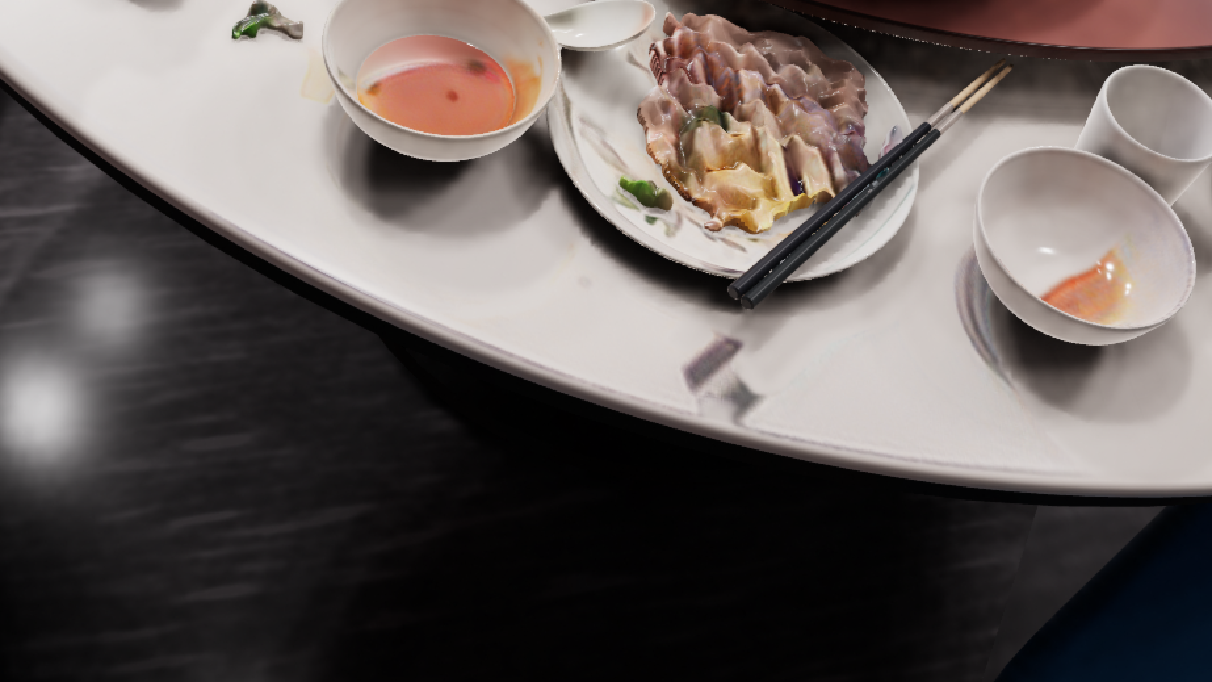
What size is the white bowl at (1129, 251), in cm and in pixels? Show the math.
Real size ≈ 11.9 cm
Edge pixels: (977, 196), (1187, 301)
Apparent size = √((1187 - 977)² + (301 - 196)²) = 235 px
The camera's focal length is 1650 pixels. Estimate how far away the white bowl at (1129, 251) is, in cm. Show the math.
Depth = focal length · real size / apparent size = 1650 · 11.9 / 235 = 83.6 cm
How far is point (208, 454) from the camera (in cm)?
156.4
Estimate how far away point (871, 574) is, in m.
1.648
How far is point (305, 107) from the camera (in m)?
0.863
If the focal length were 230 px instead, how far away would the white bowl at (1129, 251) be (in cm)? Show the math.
Depth = focal length · real size / apparent size = 230 · 11.9 / 235 = 11.6 cm
